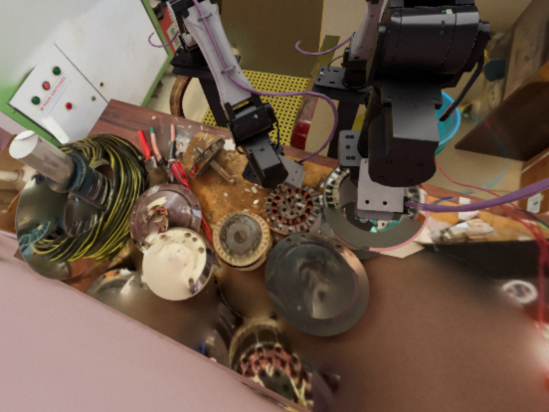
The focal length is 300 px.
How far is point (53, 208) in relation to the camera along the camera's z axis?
2.343ft

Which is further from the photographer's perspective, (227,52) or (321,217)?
(321,217)

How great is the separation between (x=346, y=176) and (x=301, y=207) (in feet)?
0.518

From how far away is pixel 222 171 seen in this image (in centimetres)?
76.9

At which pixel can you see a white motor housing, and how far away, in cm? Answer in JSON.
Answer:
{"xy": [166, 257], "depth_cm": 63.3}

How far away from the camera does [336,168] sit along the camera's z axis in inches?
23.64

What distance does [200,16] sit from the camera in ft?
1.536

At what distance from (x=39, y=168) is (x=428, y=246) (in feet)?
2.779

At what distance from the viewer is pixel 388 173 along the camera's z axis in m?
0.326

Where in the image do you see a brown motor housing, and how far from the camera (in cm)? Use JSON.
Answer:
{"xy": [155, 201], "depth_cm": 71.2}

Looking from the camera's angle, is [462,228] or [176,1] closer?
[176,1]

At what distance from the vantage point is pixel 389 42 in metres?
0.281

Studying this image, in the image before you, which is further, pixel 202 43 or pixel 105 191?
pixel 105 191

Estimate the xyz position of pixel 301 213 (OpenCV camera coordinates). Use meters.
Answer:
(0.053, 0.015, 0.718)

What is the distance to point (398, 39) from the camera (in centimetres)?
28.0

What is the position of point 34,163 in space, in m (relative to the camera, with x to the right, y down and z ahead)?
(-0.497, -0.085, 0.530)

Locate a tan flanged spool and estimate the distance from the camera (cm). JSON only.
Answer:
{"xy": [241, 228], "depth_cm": 66.2}

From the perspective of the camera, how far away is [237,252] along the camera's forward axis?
2.120 ft

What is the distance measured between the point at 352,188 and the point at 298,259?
0.593 feet

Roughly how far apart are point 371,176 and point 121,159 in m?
0.681
